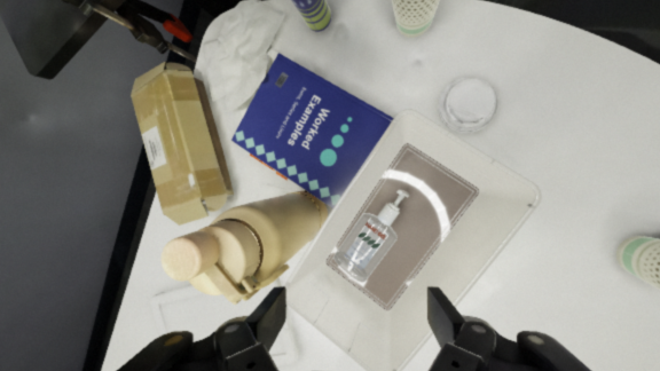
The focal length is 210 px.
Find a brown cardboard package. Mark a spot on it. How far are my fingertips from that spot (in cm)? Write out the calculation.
Where the fingertips would meet: pixel (356, 293), depth ≈ 14.3 cm
Brown cardboard package: pixel (174, 167), depth ≈ 41.4 cm
Ahead = object depth - fingertip depth = 41.4 - 14.3 = 27.1 cm
Right of the fingertips ≈ -35.5 cm
Down from the fingertips ≈ -10.1 cm
Distance = √(ahead² + right² + down²) = √(27.1² + (-35.5)² + (-10.1)²) = 45.8 cm
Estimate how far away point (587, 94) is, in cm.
33.1
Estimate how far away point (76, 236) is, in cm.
117.6
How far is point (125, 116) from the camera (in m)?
1.163
